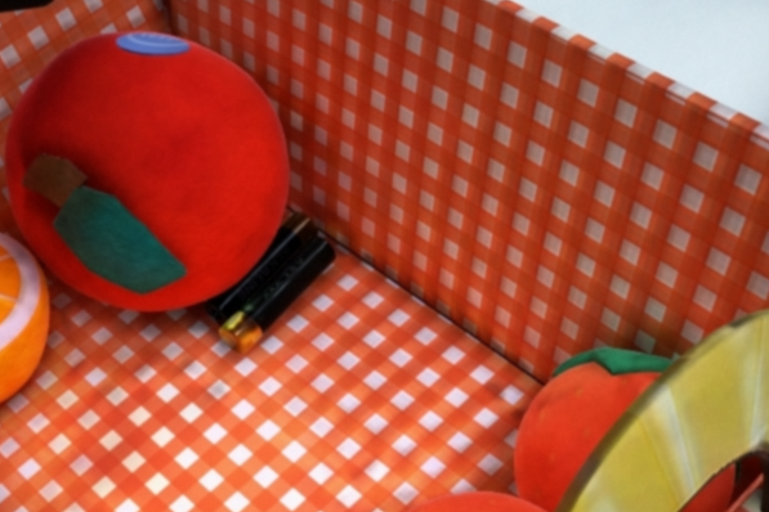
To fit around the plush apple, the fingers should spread 3.0 in.
